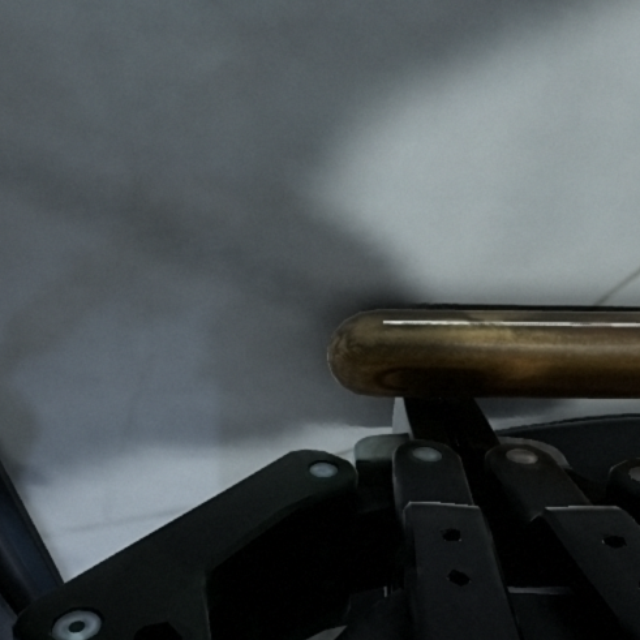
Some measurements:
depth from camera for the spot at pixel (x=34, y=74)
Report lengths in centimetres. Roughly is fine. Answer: approx. 11 centimetres
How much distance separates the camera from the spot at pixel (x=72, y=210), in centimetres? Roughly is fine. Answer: approx. 13 centimetres
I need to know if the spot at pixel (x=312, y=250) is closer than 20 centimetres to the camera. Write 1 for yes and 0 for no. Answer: 1
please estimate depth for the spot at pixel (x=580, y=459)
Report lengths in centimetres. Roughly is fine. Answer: approx. 17 centimetres
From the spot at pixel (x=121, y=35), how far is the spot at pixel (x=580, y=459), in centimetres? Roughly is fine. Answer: approx. 13 centimetres
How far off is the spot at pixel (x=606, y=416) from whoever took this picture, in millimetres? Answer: approx. 182 millimetres
